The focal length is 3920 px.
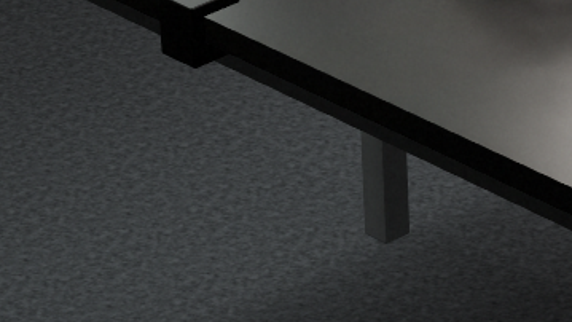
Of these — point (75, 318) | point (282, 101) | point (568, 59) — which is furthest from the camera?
point (282, 101)

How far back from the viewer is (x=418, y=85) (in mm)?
3472

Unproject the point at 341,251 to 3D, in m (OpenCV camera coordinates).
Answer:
(0.067, 0.108, 4.708)

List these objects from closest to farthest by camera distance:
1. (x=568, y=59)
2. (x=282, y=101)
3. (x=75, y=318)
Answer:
(x=568, y=59)
(x=75, y=318)
(x=282, y=101)

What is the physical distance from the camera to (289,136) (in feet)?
16.33

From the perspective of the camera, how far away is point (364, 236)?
4.74 meters

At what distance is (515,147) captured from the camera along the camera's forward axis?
132.28 inches

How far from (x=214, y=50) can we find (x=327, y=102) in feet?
0.40

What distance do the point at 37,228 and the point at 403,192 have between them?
1.497 ft

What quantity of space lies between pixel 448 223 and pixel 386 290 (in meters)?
0.17

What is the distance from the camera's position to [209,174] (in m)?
4.90

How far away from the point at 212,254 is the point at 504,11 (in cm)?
118.3

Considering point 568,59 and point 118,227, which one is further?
point 118,227

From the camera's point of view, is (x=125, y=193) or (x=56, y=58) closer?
(x=125, y=193)

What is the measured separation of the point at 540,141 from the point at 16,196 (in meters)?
1.60

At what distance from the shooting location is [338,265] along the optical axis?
467.7 cm

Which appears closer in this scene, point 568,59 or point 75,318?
point 568,59

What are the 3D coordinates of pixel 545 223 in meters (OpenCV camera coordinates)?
(0.314, 0.076, 4.743)

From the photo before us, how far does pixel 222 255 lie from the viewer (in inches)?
185.47

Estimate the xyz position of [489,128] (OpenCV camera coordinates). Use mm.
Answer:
(177, -28, 3393)

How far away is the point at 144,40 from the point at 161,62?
74mm

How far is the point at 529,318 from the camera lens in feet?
14.92

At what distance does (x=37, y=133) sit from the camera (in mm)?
5017
